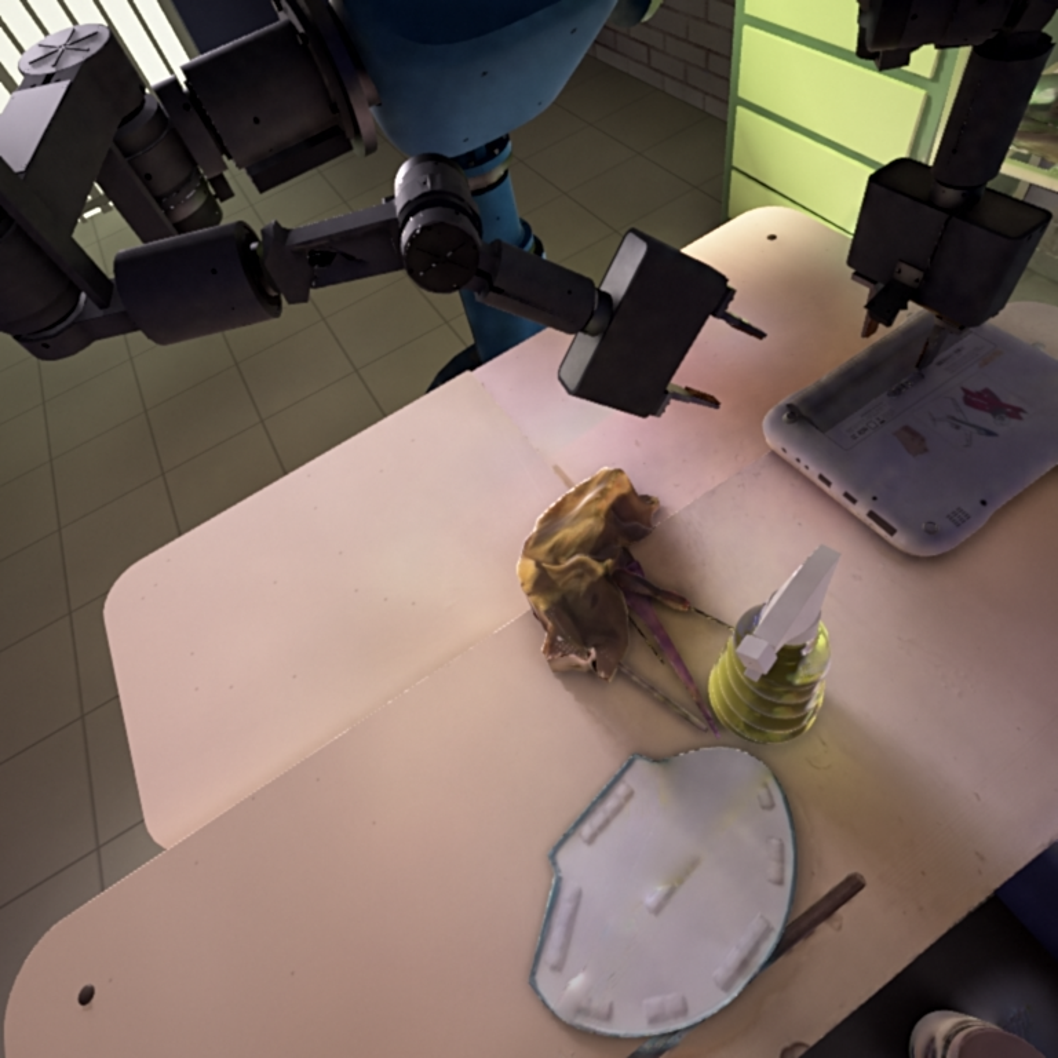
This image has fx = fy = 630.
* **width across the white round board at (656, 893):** 17 cm
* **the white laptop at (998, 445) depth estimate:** 57 cm
